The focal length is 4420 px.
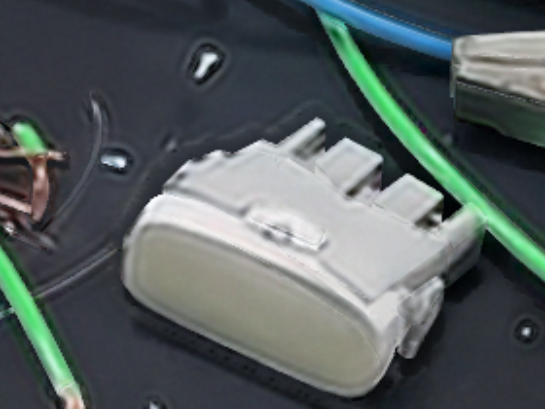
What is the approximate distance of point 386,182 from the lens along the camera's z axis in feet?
2.146

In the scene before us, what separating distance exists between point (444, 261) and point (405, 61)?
0.049 metres

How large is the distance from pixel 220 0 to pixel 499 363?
78 mm

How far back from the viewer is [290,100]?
0.663m

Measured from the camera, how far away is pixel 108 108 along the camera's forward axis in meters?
0.662

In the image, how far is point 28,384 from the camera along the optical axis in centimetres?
63.2

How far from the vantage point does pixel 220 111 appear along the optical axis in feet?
2.171

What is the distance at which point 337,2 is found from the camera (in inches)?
26.07

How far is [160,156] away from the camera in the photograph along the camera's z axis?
2.154 ft

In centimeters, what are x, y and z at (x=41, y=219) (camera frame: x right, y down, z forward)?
(-3.4, 0.2, 65.0)

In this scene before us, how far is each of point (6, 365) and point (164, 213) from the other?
32 mm

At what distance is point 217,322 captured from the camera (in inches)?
24.90

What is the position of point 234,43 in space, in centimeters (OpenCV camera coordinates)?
(-0.6, -2.4, 67.0)

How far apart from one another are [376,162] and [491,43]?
0.088ft
